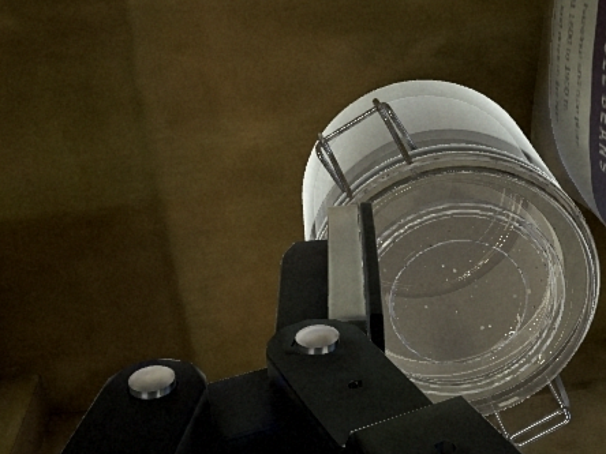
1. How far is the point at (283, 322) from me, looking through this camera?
0.135 m
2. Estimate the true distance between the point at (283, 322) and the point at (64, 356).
0.325 m
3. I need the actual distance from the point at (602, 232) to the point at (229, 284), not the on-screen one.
0.155 m
